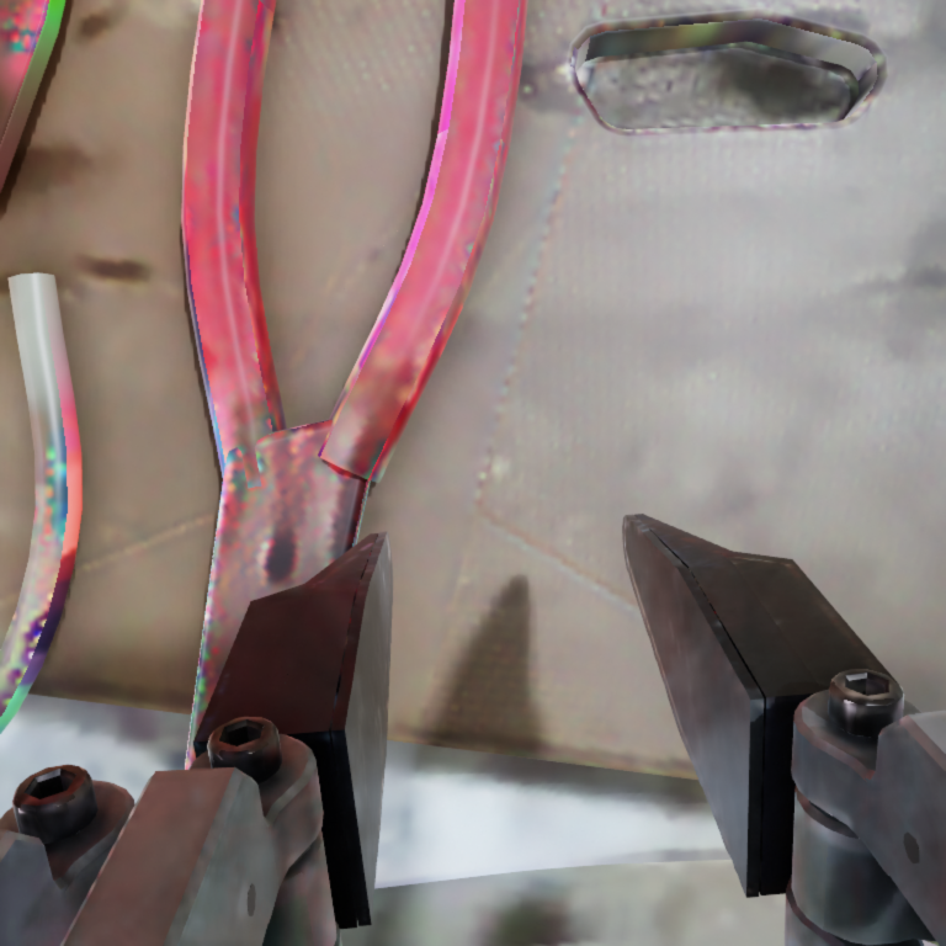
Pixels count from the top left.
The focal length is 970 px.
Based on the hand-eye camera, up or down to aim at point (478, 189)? up
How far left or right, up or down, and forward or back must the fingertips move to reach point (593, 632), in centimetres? 1.9 cm to the right, 3.2 cm down, 3.3 cm forward
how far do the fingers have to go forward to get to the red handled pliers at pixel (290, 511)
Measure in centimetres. approx. 3.2 cm
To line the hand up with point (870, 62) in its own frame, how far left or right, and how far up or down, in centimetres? 7.1 cm to the right, 6.9 cm up
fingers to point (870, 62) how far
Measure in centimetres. approx. 11.8 cm
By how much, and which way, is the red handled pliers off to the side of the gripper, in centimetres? 3.6 cm to the left
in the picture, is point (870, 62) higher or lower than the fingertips higher
